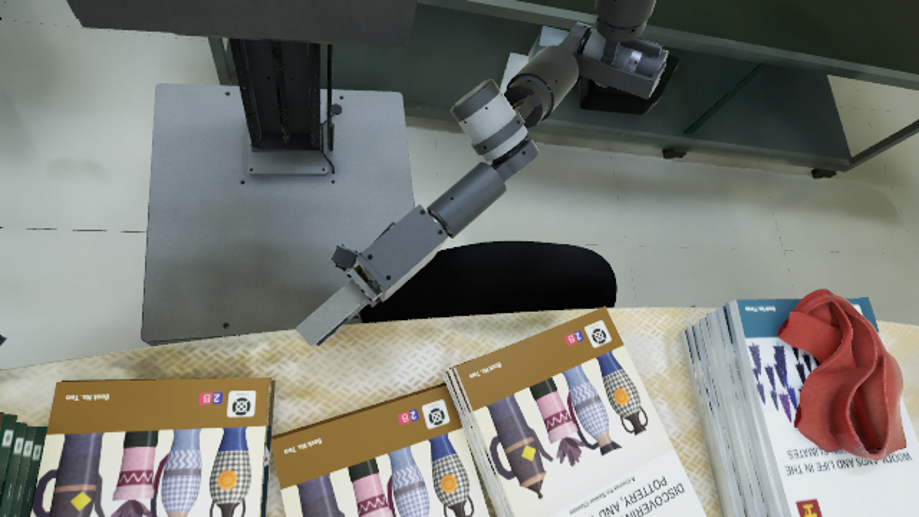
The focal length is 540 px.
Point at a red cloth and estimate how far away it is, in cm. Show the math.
Position in the image: (857, 382)
Endpoints: (827, 290), (859, 457)
Size in the image = √((859 − 827)² + (457 − 290)²) = 170 px
Physical size ≈ 19.6 cm
Depth = focal length × physical size / size in the image = 540 × 19.6 / 170 = 62.3 cm
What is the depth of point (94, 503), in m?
0.537
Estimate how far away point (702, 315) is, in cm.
81.4
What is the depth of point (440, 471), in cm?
61.9
